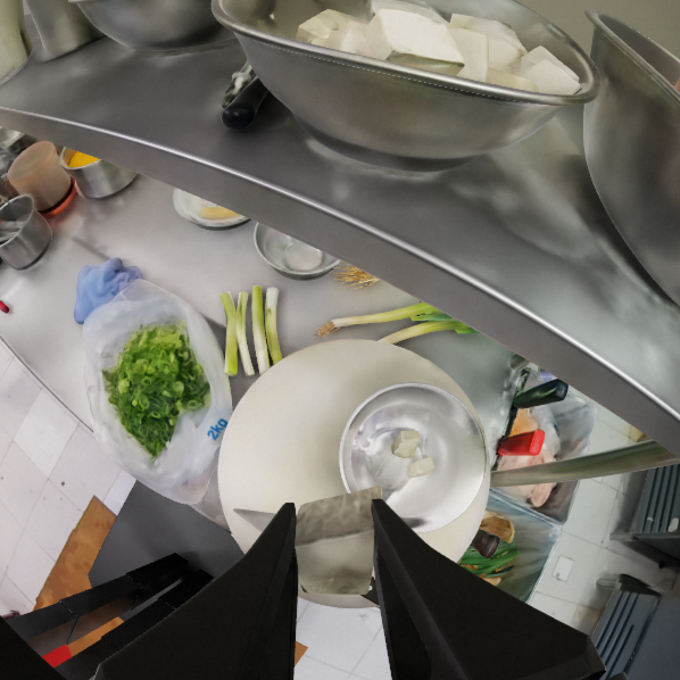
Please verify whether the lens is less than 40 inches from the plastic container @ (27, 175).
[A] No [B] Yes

[B]

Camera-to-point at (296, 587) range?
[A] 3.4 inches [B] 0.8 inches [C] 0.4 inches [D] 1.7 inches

[A]

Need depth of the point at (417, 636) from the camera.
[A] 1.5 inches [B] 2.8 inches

[B]

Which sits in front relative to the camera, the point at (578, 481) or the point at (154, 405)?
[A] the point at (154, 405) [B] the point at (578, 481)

[A]

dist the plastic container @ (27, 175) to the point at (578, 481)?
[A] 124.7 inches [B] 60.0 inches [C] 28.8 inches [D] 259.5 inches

[B]

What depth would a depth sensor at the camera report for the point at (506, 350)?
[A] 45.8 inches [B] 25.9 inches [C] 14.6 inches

[B]

